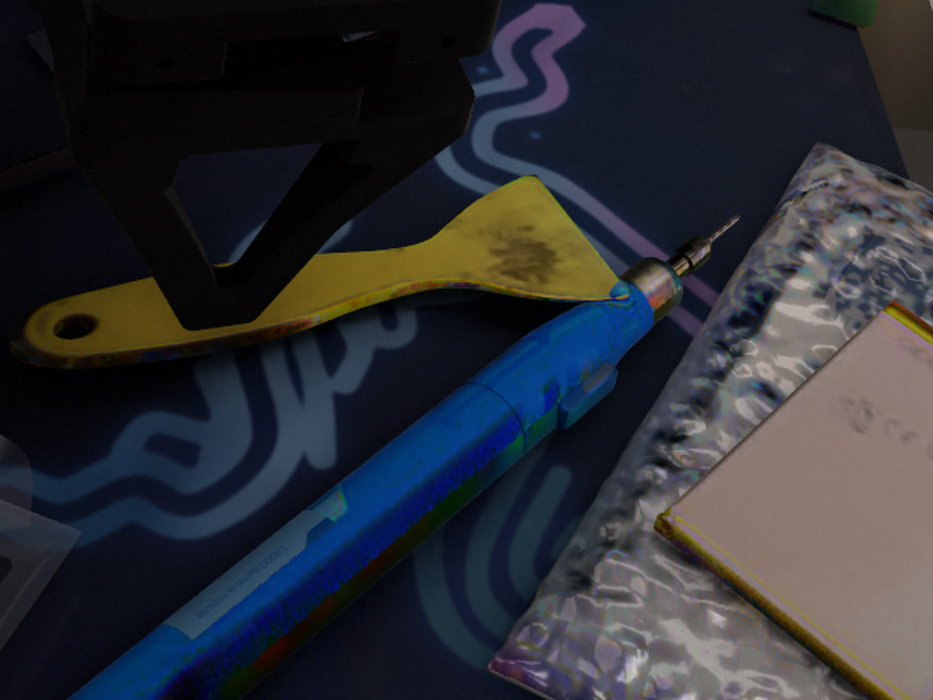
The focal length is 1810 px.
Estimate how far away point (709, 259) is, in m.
0.437
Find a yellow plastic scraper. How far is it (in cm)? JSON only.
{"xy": [546, 263], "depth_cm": 40.8}
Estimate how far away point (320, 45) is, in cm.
30.1
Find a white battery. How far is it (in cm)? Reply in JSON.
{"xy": [897, 518], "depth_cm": 37.2}
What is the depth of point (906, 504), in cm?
37.5
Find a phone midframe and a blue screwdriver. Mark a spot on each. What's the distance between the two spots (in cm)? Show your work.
Phone midframe: pixel (32, 172), depth ≈ 41.1 cm
Blue screwdriver: pixel (178, 654), depth ≈ 31.4 cm
Gap in the image plane ≈ 9.8 cm
Depth gap = 41.1 - 31.4 = 9.7 cm
Straight-line distance = sqrt(gap in the image plane^2 + depth gap^2) = sqrt(9.8^2 + 9.7^2) = 13.8 cm
